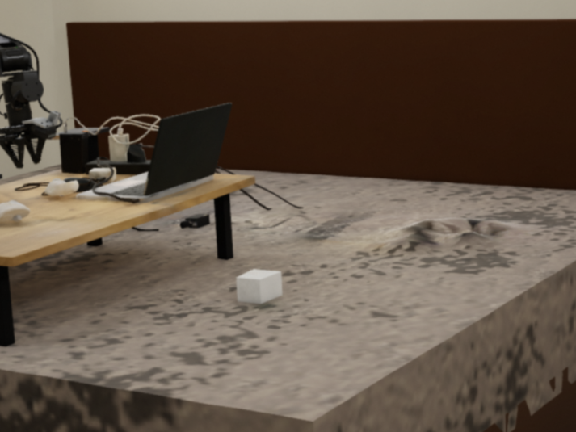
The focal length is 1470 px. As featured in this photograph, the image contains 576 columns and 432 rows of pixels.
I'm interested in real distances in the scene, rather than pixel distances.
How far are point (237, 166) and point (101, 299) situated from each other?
5.516 feet

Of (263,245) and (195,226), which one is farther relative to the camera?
(195,226)

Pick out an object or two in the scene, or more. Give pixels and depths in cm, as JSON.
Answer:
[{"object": "black plug adapter", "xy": [199, 218], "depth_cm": 412.8}, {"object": "laptop", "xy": [191, 159], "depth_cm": 355.9}, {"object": "white controller", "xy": [15, 215], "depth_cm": 326.5}]

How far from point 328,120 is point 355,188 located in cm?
31.2

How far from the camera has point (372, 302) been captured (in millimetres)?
3266

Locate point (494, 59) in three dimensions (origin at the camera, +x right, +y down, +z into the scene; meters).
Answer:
(0.626, -0.474, 4.434)

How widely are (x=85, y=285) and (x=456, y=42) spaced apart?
1.552 metres

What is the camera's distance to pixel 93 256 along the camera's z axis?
383.3 cm

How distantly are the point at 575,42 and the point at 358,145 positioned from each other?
81.8 cm

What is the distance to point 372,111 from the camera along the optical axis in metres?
4.694

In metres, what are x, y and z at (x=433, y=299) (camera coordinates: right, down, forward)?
(0.324, 0.185, 3.263)

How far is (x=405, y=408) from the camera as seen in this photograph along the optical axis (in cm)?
281.9

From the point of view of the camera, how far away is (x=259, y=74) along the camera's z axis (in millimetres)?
4896

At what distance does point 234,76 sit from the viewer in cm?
495.1

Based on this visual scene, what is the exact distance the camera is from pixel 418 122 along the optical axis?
4.614 metres

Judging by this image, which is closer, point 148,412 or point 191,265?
point 148,412

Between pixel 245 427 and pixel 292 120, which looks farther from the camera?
pixel 292 120

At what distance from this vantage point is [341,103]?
475.1 cm
